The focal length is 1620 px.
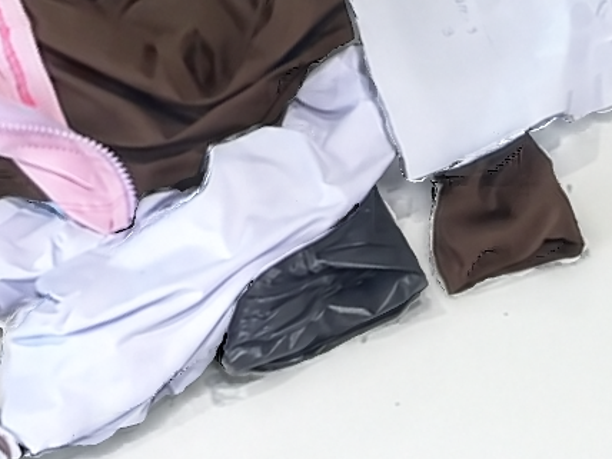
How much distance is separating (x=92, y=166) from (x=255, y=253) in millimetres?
119

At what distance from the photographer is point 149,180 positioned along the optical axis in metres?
0.831

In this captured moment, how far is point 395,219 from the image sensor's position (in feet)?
2.721

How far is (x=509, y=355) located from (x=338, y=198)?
0.375ft

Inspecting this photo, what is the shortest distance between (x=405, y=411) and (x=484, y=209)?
127mm

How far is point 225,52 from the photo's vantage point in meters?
0.861

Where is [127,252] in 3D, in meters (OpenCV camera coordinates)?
(-0.086, 0.011, 0.785)

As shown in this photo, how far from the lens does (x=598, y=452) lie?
2.427 feet

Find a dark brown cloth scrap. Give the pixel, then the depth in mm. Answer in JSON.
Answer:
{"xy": [518, 185], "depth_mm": 849}

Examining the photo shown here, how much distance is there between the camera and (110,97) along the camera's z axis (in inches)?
32.78

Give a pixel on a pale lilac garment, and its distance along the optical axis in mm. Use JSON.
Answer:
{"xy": [120, 293], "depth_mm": 762}

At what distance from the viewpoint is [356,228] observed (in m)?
0.786

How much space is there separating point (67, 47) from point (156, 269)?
145 millimetres

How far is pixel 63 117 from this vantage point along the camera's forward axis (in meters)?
0.840

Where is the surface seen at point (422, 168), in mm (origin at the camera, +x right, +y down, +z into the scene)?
(60, -31, 831)

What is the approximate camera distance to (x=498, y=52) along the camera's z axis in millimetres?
869
